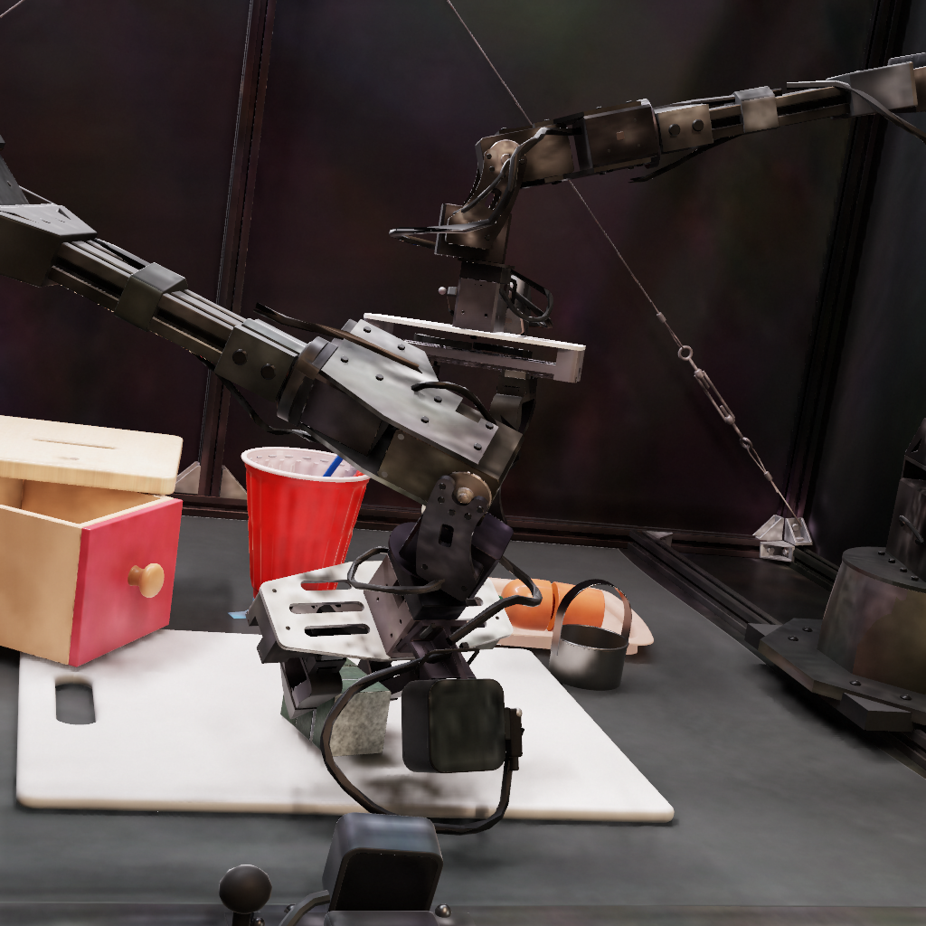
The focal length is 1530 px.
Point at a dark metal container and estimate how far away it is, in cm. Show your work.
Position in the image: (598, 652)
Endpoints: (582, 688), (600, 579)
Size in pixels = √((600 - 582)² + (688 - 579)²) = 110 px
Actual size ≈ 7.8 cm
Depth = focal length · actual size / size in pixels = 1530 · 7.8 / 110 = 108.5 cm
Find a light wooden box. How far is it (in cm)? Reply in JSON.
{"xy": [24, 439], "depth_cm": 107.9}
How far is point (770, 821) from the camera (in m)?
0.893
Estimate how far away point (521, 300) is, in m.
1.097
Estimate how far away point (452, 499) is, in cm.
76.0
